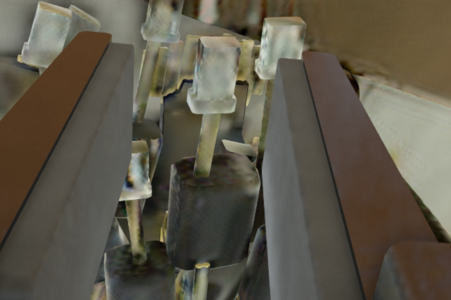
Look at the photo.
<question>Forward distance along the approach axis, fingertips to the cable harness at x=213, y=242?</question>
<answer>~0.018 m.</answer>
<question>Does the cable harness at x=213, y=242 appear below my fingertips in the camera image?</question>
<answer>Yes.</answer>
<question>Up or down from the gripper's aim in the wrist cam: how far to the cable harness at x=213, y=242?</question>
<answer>Down: 0.036 m.</answer>
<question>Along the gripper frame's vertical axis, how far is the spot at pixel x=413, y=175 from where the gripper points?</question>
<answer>Down: 0.053 m.</answer>
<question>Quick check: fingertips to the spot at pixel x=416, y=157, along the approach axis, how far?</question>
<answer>~0.074 m.</answer>
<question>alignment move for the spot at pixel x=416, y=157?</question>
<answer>Right: 0.055 m and down: 0.047 m.</answer>
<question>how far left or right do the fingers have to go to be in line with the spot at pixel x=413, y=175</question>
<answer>Right: 0.056 m.</answer>
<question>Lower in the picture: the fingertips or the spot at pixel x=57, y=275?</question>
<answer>The spot at pixel x=57, y=275.</answer>
